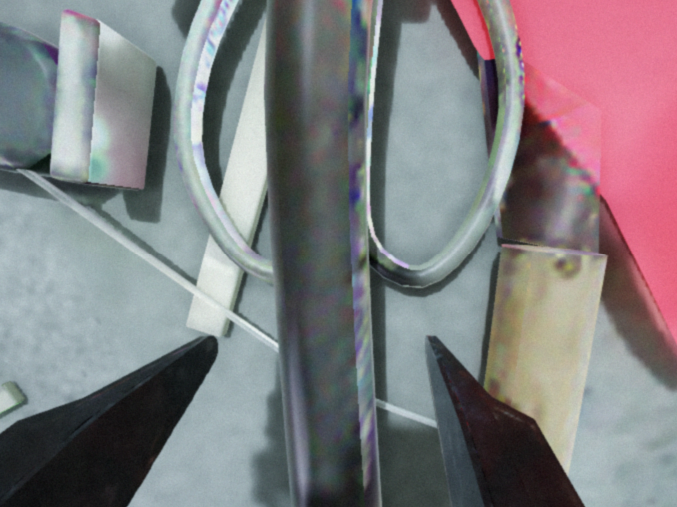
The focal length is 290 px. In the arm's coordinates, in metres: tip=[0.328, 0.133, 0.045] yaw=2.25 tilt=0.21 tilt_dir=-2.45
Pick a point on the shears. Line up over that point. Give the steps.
Shears: pixel (513, 89)
Spot straight below the gripper: (333, 314)
Error right in the picture ~ 0.059 m
Error up in the picture ~ 0.077 m
Picture right, in the arm's axes = (cos(yaw), sin(yaw)) = (cos(2.25), sin(2.25)) = (-0.628, 0.778)
Picture up, in the arm's axes = (-sin(yaw), cos(yaw)) = (-0.778, -0.628)
Move = error right * picture right + error up * picture up = 0.059 * (-0.628, 0.778) + 0.077 * (-0.778, -0.628) = (-0.097, -0.002) m
Goal = tip + move = (0.328, 0.133) + (-0.097, -0.002) = (0.231, 0.131) m
Distance to move = sqrt((-0.097)**2 + (-0.002)**2) = 0.097 m
Lined up to begin with (within 0.02 m)? 0.097 >= 0.02, so no
